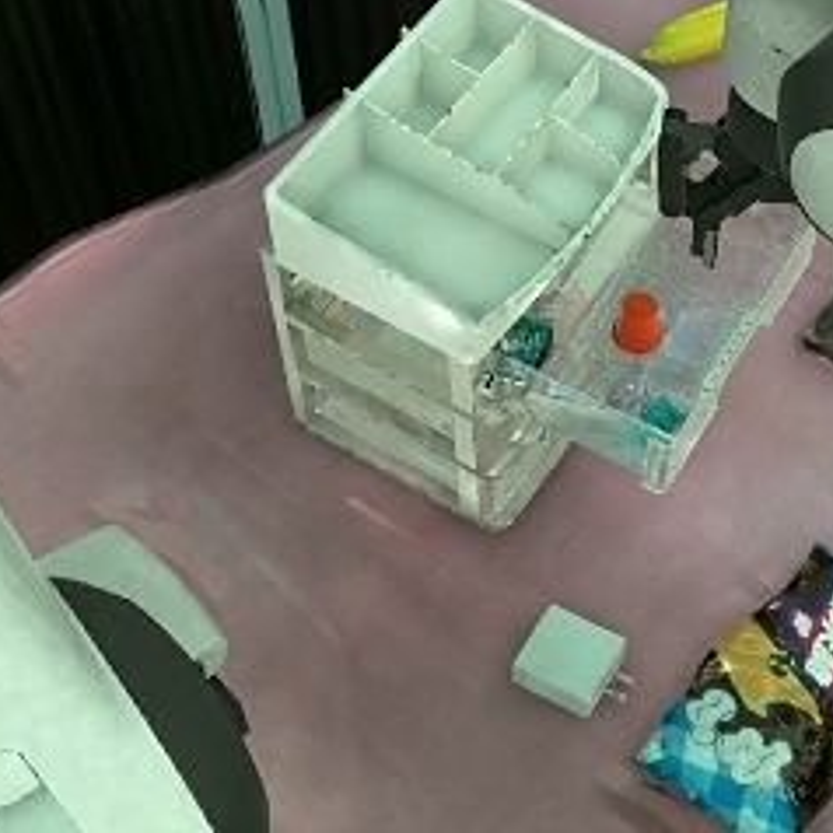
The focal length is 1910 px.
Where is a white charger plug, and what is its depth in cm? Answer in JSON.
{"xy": [561, 656], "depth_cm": 114.4}
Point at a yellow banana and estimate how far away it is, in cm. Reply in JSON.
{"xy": [673, 40], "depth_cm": 143.3}
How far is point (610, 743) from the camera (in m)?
1.14
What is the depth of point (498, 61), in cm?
114.4
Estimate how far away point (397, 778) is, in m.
1.12
